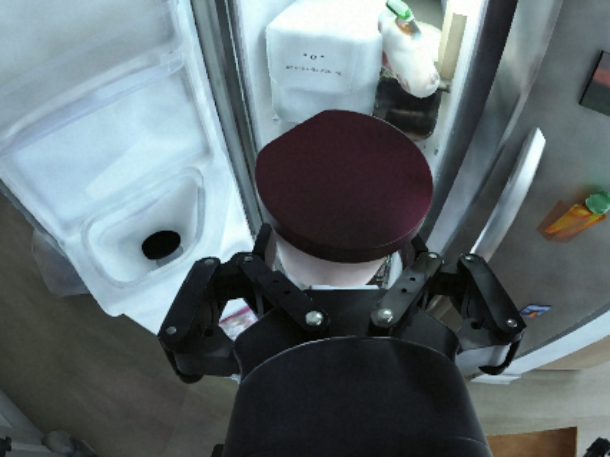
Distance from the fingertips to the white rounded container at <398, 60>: 34 cm.
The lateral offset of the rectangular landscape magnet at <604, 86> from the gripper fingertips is 26 cm to the right.
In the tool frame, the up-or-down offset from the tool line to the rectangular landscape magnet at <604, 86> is 11 cm up.
